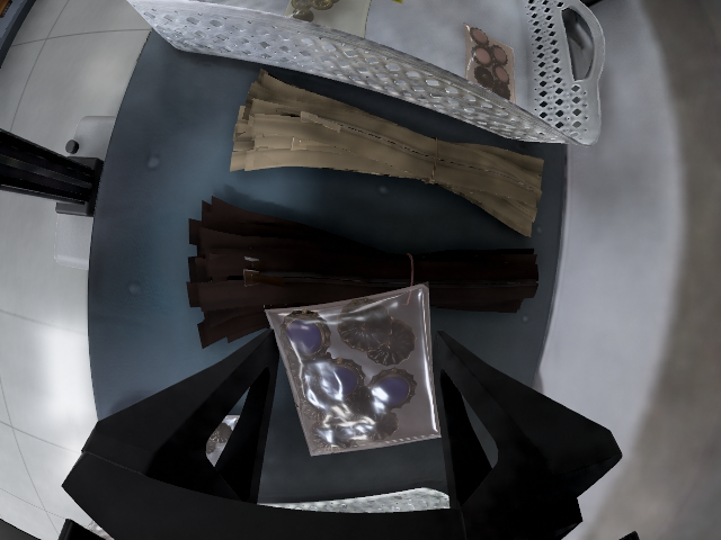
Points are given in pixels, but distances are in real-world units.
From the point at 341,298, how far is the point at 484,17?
28.8 cm

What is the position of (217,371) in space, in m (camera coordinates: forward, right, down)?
(0.074, -0.037, 0.027)

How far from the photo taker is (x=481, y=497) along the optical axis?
0.199 feet

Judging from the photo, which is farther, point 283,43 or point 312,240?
point 312,240

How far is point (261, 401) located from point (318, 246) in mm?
99

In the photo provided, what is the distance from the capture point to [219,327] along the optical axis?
162mm

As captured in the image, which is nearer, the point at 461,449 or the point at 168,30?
the point at 461,449

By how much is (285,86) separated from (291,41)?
0.124 feet

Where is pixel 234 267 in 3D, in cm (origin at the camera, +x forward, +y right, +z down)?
(15.3, -6.5, -0.1)

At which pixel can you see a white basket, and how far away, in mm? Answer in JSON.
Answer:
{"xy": [430, 65], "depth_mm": 124}

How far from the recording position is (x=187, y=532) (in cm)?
3.0

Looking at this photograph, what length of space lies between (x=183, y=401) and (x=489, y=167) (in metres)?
0.214

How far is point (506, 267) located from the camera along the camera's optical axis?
21.6cm

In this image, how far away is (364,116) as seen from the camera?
174 mm

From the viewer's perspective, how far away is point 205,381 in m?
0.067

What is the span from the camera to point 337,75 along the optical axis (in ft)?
0.551

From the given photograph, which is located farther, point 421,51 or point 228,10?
point 421,51

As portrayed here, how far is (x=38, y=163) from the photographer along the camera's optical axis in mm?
357
